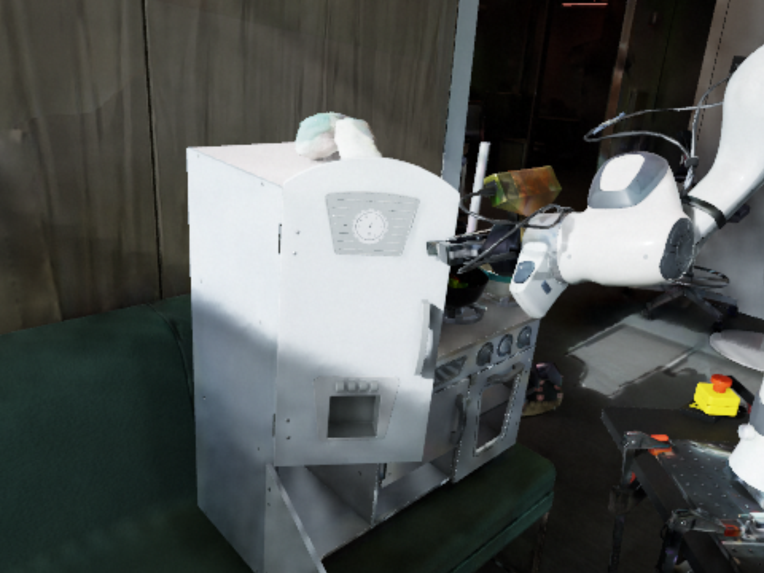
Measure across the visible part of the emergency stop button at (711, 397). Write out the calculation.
Physical size ≈ 10.5 cm
Edge pixels: (705, 421), (718, 374)
Apparent size = √((718 - 705)² + (421 - 374)²) = 49 px
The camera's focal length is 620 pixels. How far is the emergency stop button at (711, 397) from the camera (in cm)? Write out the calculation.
Distance = focal length × physical size / apparent size = 620 × 10.5 / 49 = 132.9 cm
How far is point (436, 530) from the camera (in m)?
1.368
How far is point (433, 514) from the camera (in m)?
1.416
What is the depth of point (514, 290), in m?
0.728
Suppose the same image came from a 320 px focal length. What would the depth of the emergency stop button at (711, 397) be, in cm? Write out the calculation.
Distance = focal length × physical size / apparent size = 320 × 10.5 / 49 = 68.6 cm
